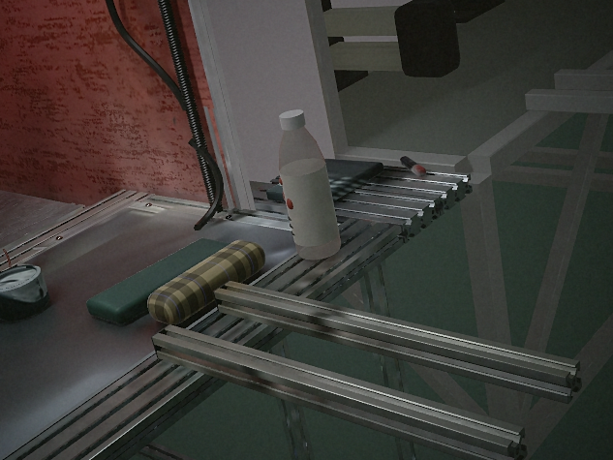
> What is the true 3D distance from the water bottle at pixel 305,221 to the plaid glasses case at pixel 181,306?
approx 0.20 m
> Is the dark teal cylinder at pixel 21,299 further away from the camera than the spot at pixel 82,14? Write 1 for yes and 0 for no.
0
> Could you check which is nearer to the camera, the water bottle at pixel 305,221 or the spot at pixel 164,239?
The water bottle at pixel 305,221 sits closer.
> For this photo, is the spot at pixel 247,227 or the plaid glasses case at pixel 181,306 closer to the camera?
The plaid glasses case at pixel 181,306 is closer.
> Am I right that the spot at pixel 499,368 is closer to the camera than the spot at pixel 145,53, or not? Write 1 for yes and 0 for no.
1
